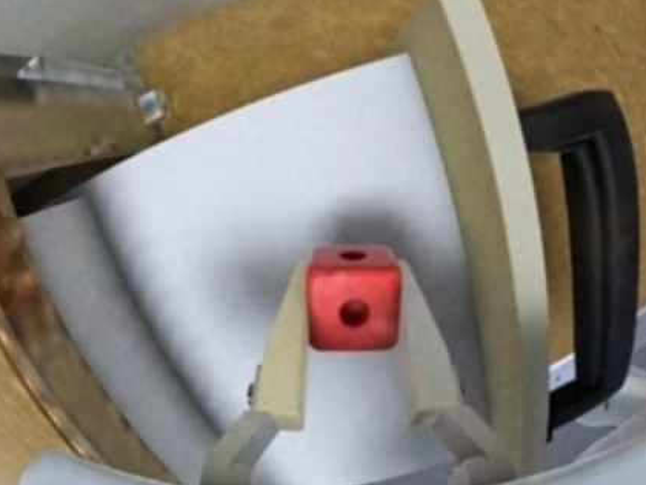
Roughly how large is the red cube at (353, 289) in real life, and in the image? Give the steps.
Real size ≈ 4.3 cm
Opposite edges: (353, 246), (353, 351)
Size in the image = 351 − 246 = 105 px
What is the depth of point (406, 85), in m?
0.180
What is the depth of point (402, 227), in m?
0.198
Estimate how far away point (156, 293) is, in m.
0.206
